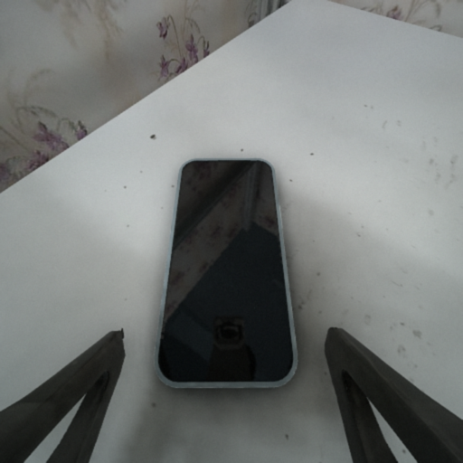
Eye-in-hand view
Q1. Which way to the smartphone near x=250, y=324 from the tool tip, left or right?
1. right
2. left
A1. 1

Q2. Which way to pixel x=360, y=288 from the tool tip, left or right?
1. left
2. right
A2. 2

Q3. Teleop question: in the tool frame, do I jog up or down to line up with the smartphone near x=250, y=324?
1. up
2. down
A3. 2

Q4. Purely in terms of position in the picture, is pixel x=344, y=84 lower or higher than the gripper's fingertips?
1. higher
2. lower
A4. 1

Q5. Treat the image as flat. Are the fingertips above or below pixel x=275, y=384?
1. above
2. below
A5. 1

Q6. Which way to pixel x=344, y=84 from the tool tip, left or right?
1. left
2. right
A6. 2

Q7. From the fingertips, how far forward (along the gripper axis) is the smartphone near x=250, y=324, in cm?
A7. 1.6 centimeters.

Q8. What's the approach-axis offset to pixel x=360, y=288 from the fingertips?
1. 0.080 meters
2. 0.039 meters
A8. 2

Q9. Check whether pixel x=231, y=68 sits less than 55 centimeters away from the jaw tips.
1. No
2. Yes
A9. 2

